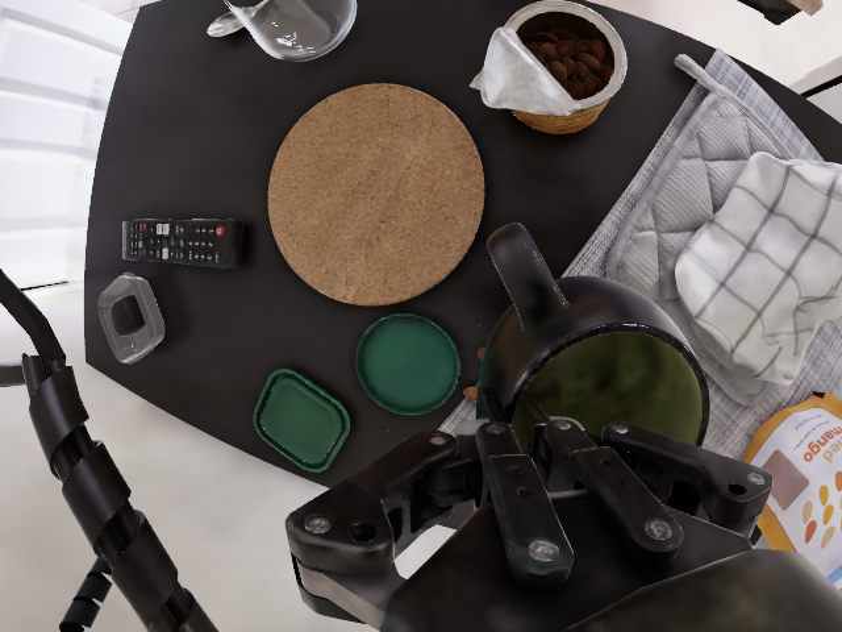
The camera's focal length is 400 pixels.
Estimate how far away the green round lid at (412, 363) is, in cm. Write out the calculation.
True span ≈ 8.9 cm
Edges: (355, 363), (460, 363)
Apparent span = 460 - 355 = 105 px
Depth = focal length * true span / apparent span = 400 * 8.9 / 105 = 33.9 cm
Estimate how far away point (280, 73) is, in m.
0.308
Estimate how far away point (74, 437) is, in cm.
4.9
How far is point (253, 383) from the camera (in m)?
0.370
